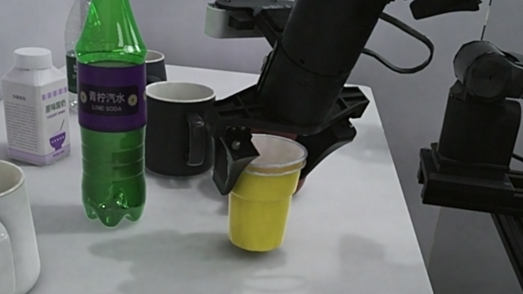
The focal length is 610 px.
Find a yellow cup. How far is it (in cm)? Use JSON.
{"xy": [248, 219], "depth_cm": 53.0}
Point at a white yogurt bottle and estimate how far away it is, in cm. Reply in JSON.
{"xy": [46, 143], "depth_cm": 70.1}
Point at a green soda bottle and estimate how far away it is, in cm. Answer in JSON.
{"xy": [117, 183], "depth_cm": 56.2}
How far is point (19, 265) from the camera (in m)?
0.46
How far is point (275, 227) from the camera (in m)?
0.54
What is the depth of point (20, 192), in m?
0.46
